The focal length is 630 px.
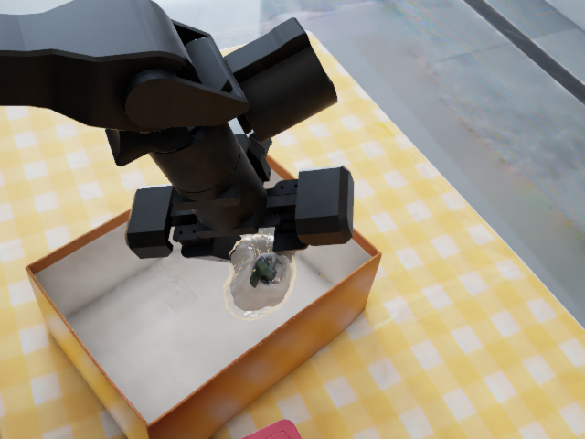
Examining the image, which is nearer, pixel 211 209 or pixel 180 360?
pixel 211 209

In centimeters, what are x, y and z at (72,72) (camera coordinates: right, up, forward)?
(-11.6, 7.8, 33.4)

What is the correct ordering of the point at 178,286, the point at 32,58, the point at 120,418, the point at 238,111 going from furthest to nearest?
the point at 178,286 > the point at 120,418 > the point at 238,111 > the point at 32,58

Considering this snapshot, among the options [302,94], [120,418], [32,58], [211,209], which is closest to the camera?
[32,58]

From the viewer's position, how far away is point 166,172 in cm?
42.7

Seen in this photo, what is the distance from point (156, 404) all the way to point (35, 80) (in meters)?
0.40

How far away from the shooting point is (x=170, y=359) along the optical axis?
0.67 metres

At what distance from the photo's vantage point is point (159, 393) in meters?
0.64

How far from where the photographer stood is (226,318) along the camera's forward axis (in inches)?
27.74

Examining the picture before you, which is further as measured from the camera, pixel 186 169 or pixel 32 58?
pixel 186 169

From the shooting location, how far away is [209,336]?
0.69 m

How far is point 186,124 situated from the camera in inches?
14.73

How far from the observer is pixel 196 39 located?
0.41 meters

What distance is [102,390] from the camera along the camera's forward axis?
57.9 cm

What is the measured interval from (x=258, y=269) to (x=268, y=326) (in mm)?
201

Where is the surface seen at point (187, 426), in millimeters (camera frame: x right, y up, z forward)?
(-93, -184, 560)

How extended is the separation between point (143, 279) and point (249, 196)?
1.017ft

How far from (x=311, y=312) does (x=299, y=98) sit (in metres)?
0.26

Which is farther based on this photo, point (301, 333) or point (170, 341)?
point (170, 341)

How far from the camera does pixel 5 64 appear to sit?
0.32 m

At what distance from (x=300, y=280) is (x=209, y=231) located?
27.9 cm

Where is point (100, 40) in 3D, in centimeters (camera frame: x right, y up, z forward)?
(-10.3, 9.6, 33.8)

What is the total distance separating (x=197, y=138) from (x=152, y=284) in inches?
14.26
